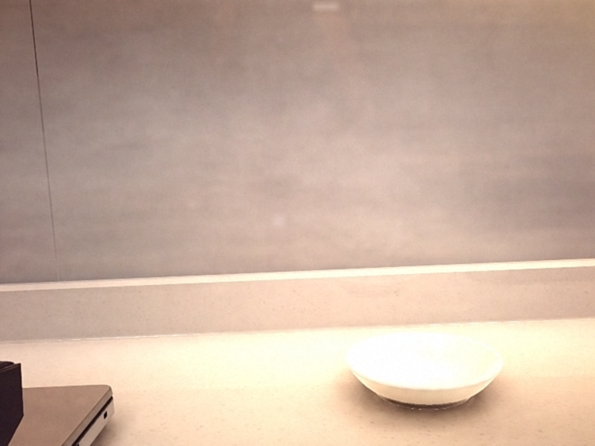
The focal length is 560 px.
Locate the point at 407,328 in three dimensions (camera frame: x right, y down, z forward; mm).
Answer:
(98, 95, 498)

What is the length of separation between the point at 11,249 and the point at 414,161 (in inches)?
14.95

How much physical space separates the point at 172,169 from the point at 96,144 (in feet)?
0.24

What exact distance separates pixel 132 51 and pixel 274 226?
200mm

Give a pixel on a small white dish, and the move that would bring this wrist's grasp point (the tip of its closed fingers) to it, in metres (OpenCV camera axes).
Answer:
(399,375), offset (0.065, 0.077, 0.294)

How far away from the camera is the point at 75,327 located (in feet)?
1.67

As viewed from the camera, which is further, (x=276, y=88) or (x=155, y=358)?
(x=276, y=88)

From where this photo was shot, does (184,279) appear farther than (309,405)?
Yes

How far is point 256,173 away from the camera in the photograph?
1.652 ft

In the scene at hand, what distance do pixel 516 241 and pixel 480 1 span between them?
0.21 m

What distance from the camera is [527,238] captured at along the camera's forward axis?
0.51 metres

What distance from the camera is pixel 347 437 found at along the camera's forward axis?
311 mm

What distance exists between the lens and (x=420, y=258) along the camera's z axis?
1.671 feet

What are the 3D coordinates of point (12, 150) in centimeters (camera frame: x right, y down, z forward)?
(-25.9, -6.6, 50.6)

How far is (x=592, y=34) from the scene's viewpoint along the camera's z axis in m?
0.48

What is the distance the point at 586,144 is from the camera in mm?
494

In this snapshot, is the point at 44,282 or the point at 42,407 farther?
the point at 44,282

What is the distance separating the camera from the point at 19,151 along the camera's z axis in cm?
50.6
